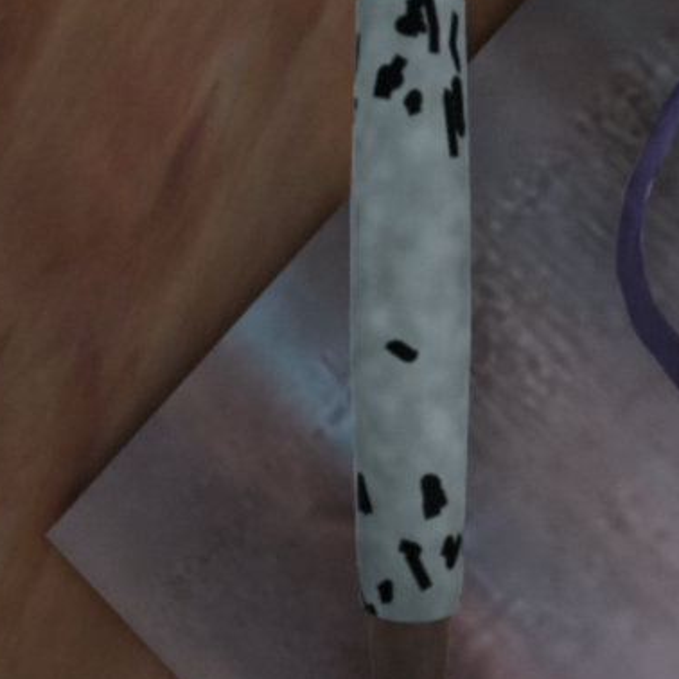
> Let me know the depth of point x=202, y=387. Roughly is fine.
~23cm
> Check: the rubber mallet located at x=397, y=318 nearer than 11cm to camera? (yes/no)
No
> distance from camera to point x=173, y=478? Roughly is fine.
~23cm
